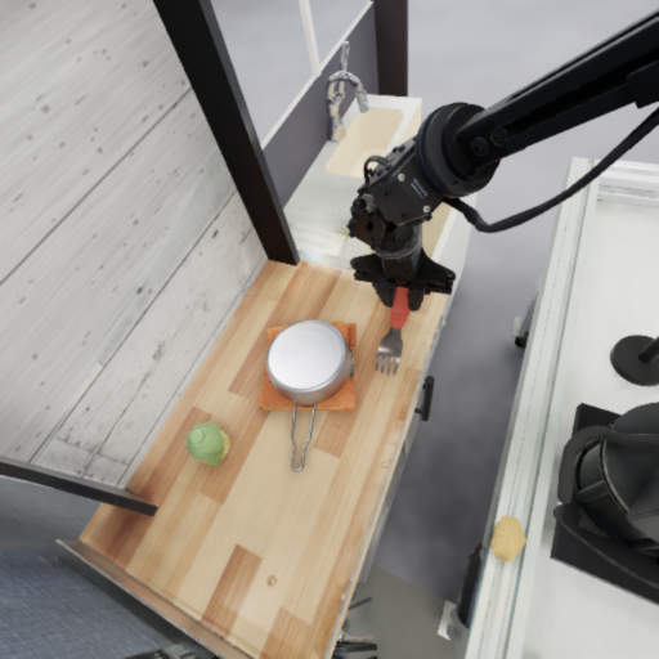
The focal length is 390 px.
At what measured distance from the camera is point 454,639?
546 mm

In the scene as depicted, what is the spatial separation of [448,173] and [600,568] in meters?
0.323

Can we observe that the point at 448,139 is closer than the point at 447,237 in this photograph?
Yes

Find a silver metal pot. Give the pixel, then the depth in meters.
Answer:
(299, 376), 0.394 meters

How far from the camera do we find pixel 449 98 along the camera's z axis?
1.505 metres

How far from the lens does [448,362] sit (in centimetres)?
95.9

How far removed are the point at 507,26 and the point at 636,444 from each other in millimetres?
2085

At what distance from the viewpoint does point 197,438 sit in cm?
36.6

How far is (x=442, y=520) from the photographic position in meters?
0.789

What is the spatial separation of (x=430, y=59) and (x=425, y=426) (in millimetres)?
1590

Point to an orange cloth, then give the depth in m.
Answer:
[350, 335], 0.445 m

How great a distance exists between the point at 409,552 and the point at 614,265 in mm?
622

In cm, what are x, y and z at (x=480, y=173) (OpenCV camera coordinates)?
(8.1, -8.3, 20.8)

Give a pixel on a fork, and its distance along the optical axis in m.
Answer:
[390,340], 0.405 m

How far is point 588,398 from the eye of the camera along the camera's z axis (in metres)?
0.421

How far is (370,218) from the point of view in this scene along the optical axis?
0.283 metres

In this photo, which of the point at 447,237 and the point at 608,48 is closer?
the point at 608,48

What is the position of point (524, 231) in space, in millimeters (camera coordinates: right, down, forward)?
(560, -283, 1123)

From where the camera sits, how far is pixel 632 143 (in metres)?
0.142

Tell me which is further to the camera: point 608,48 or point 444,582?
point 444,582
